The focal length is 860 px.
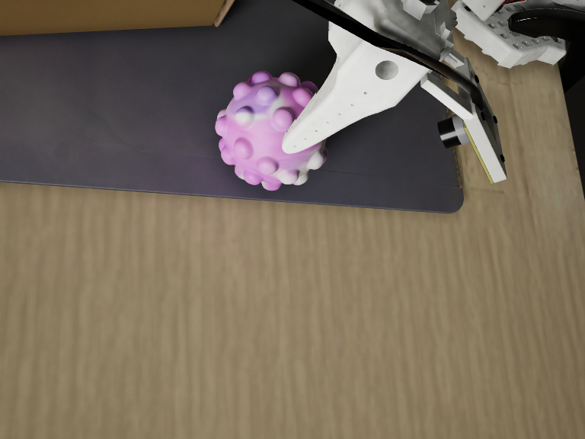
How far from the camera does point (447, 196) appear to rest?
0.544 m

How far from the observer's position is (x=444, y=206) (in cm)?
54.0

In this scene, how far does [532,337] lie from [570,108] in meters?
1.254

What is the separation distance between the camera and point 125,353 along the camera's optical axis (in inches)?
17.12

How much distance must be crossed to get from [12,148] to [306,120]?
0.162 metres

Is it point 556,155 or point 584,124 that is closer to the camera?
point 556,155

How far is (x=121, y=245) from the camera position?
17.94 inches

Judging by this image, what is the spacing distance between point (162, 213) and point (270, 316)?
0.082m

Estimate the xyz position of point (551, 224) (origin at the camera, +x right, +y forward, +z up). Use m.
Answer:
(0.172, 0.570, -0.003)

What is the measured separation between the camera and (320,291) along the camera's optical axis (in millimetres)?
488

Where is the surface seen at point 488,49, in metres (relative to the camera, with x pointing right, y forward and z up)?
(0.136, 0.596, 0.118)

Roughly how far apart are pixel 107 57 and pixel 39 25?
0.134ft

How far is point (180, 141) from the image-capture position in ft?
1.604

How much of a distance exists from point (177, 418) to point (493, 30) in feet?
1.115

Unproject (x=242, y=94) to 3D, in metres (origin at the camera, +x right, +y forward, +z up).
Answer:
(-0.027, 0.461, 0.067)

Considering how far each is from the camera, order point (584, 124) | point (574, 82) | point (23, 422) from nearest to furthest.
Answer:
point (23, 422), point (574, 82), point (584, 124)

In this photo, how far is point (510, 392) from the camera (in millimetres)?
509

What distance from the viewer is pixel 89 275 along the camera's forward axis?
443mm

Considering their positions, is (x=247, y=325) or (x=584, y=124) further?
(x=584, y=124)

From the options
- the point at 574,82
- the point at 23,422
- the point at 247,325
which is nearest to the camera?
the point at 23,422

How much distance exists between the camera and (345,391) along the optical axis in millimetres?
471

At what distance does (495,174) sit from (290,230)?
135mm

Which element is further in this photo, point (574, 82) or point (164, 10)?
point (574, 82)
